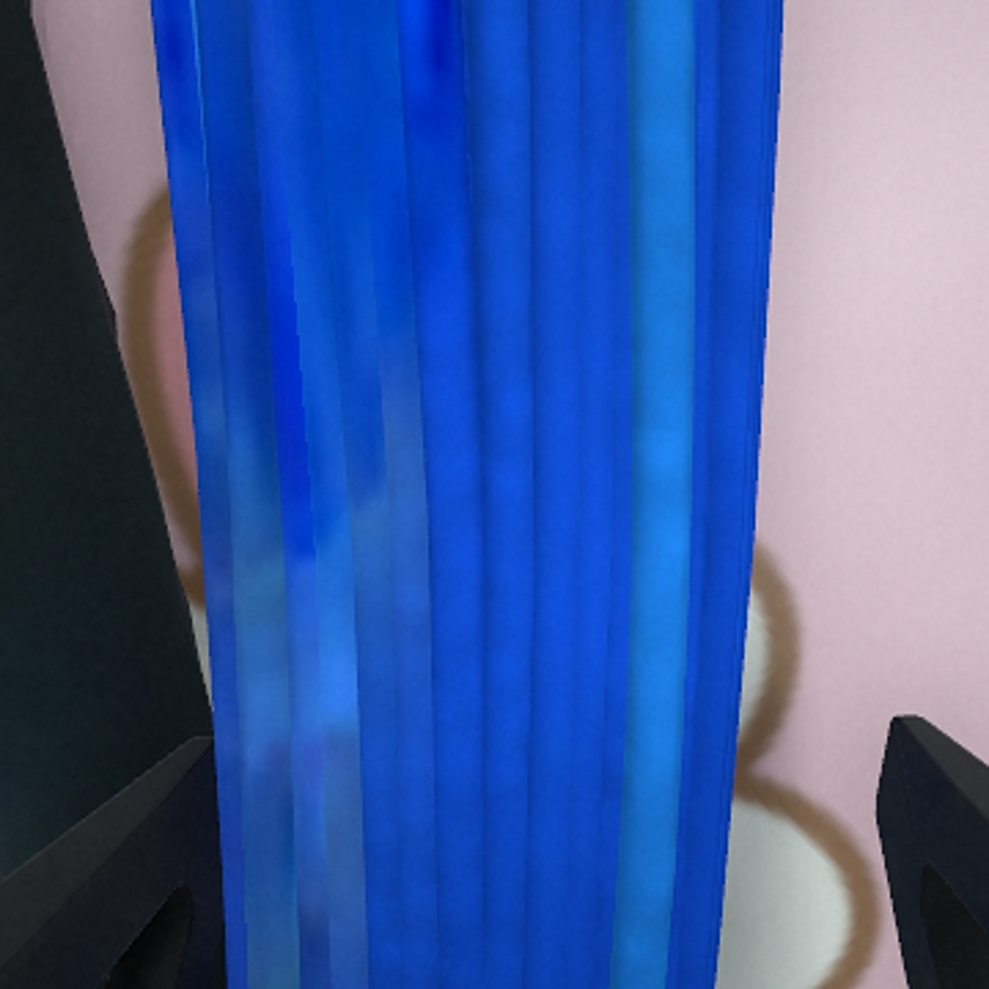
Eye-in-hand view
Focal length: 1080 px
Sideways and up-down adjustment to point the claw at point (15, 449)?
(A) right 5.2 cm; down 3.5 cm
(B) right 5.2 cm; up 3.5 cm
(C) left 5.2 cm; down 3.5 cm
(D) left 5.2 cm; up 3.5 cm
D
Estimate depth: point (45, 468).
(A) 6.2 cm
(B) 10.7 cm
B
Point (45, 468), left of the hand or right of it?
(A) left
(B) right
A
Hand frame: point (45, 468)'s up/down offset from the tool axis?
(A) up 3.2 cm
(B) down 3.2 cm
A
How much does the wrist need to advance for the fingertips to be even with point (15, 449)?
0.7 cm.
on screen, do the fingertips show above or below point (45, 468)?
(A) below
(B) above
A
